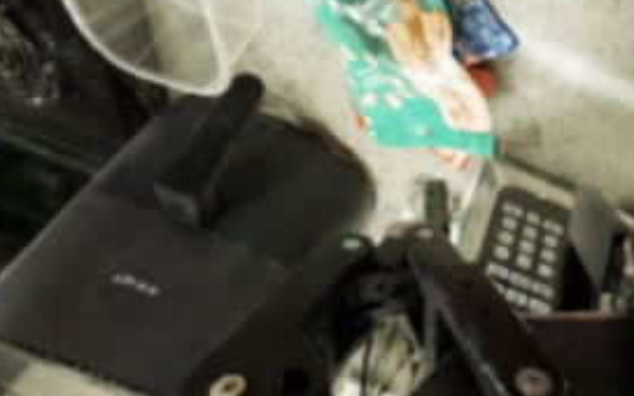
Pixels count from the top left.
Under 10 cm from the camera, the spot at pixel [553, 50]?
no
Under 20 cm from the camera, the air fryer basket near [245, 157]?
no
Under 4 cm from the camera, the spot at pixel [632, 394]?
no
